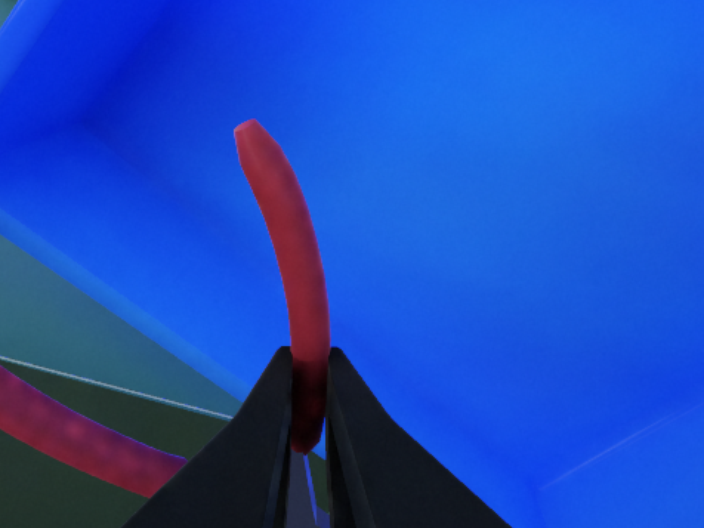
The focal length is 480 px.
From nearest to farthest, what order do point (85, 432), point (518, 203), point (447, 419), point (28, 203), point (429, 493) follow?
1. point (429, 493)
2. point (85, 432)
3. point (28, 203)
4. point (518, 203)
5. point (447, 419)

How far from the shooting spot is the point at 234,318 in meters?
0.24

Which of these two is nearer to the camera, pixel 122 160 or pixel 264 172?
pixel 264 172

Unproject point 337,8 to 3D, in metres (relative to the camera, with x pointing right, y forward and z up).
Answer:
(-0.007, 0.209, 0.119)

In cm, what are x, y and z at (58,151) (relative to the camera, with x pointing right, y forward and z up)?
(-13.7, 20.4, 5.2)

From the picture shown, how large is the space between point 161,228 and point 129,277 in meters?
0.04

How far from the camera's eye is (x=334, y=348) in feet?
0.35

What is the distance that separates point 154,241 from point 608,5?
9.39 inches

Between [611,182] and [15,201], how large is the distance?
0.29 m

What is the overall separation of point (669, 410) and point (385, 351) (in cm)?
19.9

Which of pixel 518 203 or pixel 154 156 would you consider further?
pixel 518 203

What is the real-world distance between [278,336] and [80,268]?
108mm

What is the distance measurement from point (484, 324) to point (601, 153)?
119 millimetres

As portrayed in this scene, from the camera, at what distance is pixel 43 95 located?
17.3 centimetres

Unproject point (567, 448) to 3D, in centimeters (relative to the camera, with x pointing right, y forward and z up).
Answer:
(15.1, 37.8, -12.9)

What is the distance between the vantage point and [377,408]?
0.08 meters

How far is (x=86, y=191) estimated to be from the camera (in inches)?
8.11

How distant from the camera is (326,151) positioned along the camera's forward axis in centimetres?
24.6

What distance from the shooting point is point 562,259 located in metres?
0.29

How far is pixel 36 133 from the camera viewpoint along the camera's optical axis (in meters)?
0.19

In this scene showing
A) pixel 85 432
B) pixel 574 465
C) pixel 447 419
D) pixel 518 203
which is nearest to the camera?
pixel 85 432

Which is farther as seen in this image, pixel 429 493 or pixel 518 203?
pixel 518 203

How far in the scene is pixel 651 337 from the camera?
0.33 metres
